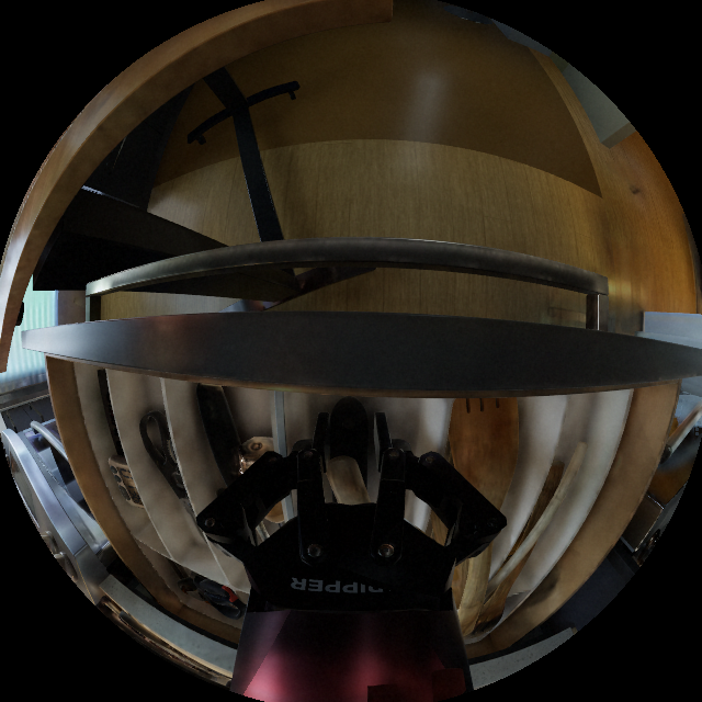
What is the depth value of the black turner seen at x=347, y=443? Depth: 16.2 centimeters.
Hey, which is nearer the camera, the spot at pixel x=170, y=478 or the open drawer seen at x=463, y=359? The open drawer seen at x=463, y=359 is in front.
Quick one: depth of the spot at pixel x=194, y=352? Roughly 6.5 centimeters.
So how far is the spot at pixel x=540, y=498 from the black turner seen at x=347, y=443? Around 20.1 centimeters, point to point.
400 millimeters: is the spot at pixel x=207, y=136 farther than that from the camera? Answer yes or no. Yes.
